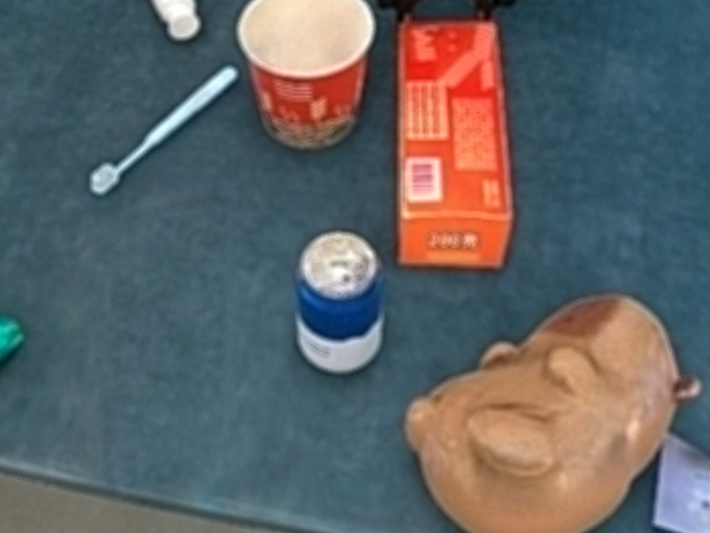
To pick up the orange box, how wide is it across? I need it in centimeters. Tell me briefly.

Around 9 cm, I'd say.

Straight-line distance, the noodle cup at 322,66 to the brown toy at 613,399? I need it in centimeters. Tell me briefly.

Looks like 44 cm.

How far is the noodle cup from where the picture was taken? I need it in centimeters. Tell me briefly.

Close to 108 cm.

